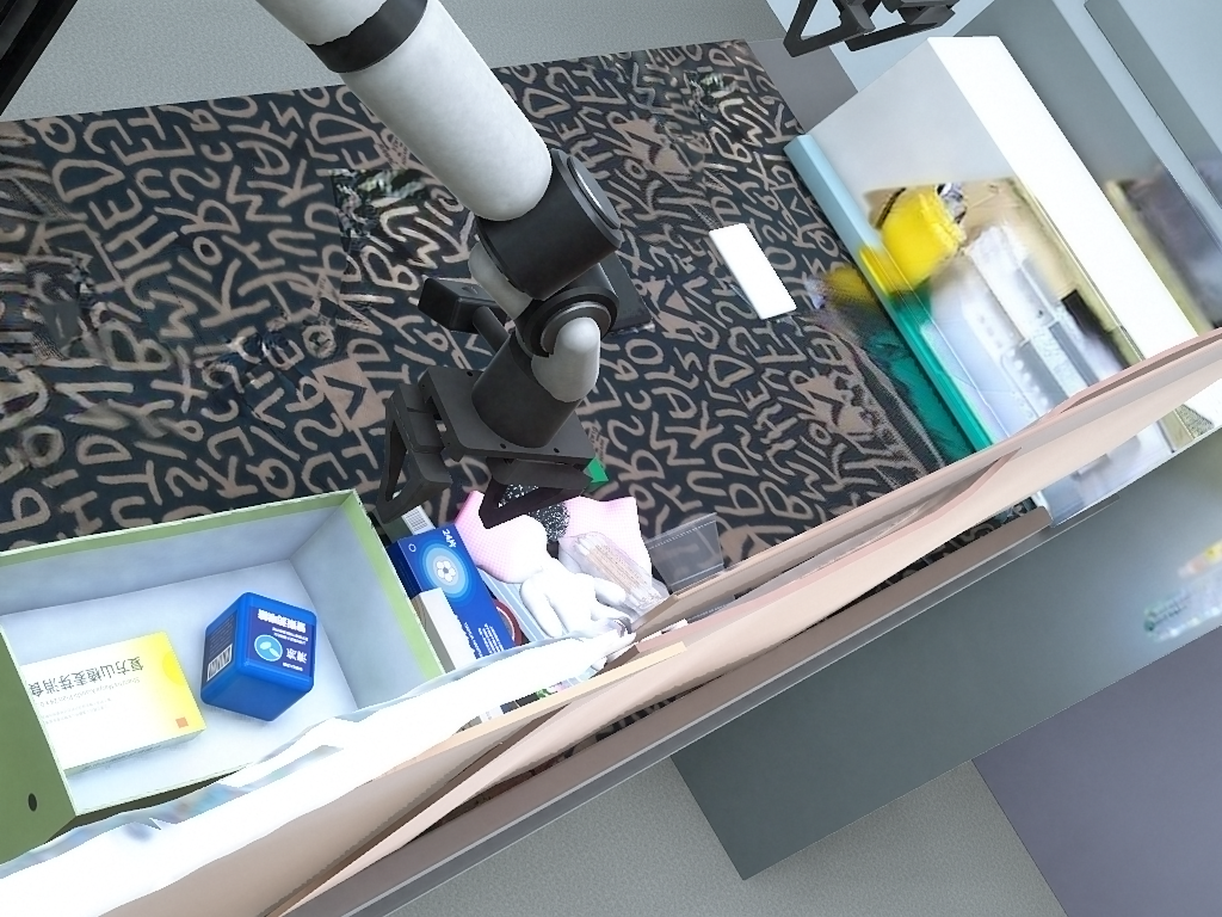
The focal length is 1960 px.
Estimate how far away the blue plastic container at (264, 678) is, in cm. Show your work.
Physical size ≈ 7.6 cm
Opposite edges: (254, 718), (264, 597)
Size in pixels = sqrt((264 - 254)^2 + (718 - 597)^2) = 121 px
Distance from the camera = focal length * physical size / size in pixels = 1960 * 7.6 / 121 = 123.1 cm
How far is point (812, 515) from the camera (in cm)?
166.4
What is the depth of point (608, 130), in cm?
176.3
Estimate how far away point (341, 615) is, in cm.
126.1
